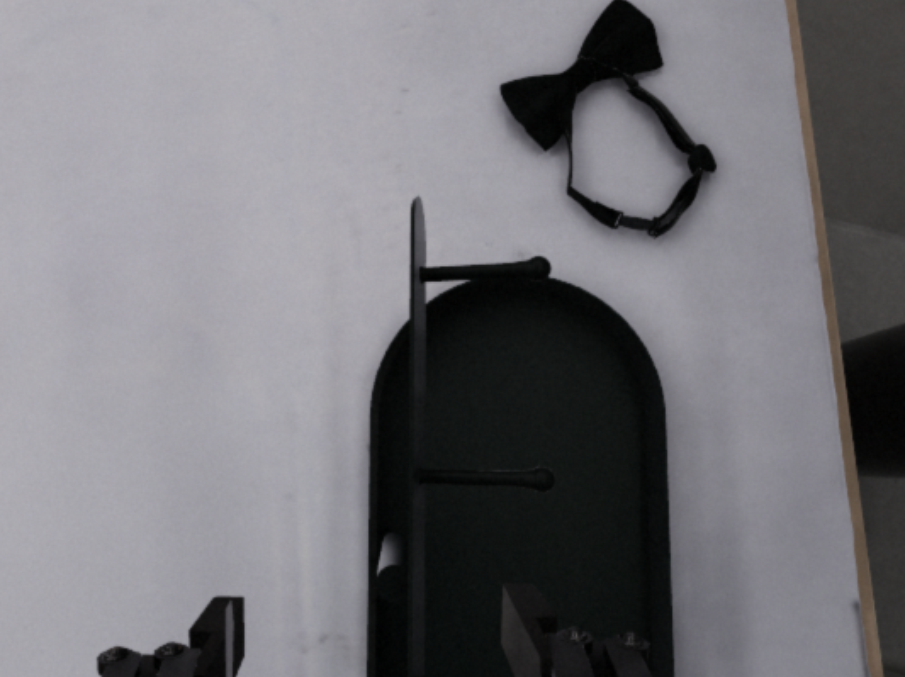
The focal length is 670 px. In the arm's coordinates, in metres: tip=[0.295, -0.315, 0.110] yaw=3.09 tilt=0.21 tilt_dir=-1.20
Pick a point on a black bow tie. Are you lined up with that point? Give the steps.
Black bow tie: pixel (634, 34)
Where the gripper would land: (387, 585)
Offset right in the image: about 0.134 m
Offset up in the image: about 0.292 m
Image right, in the arm's axes = (cos(yaw), sin(yaw)) = (cos(3.09), sin(3.09)) = (-0.999, 0.052)
Image up, in the arm's axes = (-sin(yaw), cos(yaw)) = (-0.052, -0.999)
Move = offset right * image right + offset up * image up = 0.134 * (-0.999, 0.052) + 0.292 * (-0.052, -0.999) = (-0.149, -0.285) m
New position = tip + move = (0.295, -0.315) + (-0.149, -0.285) = (0.146, -0.600) m
Length of the move = sqrt((-0.149)^2 + (-0.285)^2) = 0.322 m
Lined up (within 0.02 m)? 0.322 >= 0.02, so no
